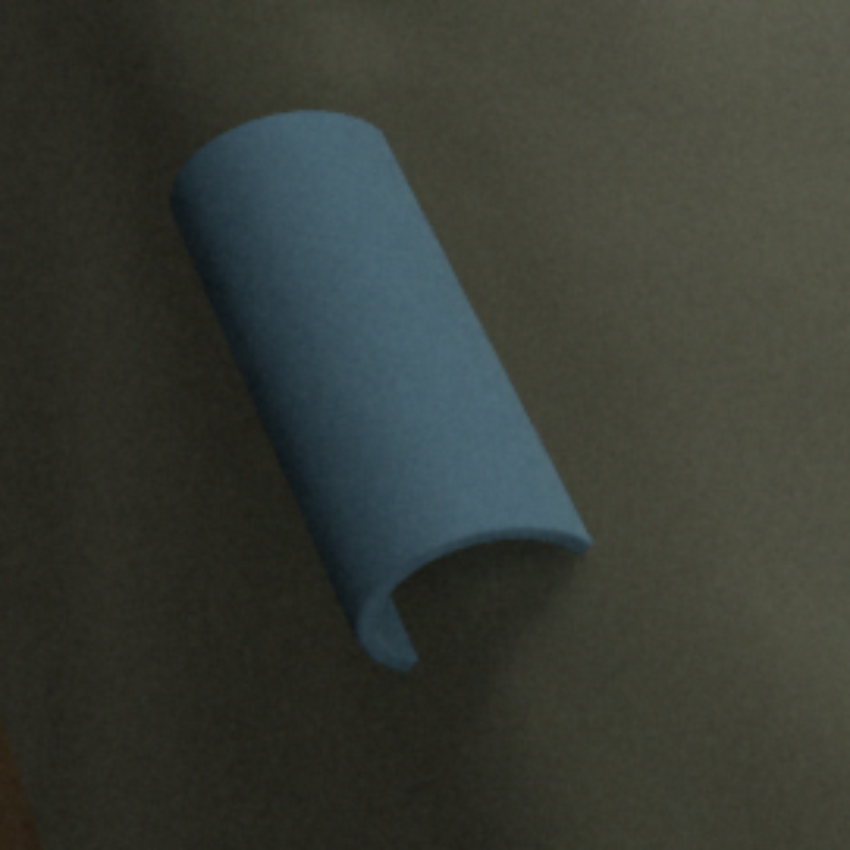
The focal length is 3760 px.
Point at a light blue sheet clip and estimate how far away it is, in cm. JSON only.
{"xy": [368, 277], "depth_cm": 28.0}
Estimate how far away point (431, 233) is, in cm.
28.9
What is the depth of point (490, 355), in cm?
27.7
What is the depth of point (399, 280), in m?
0.280
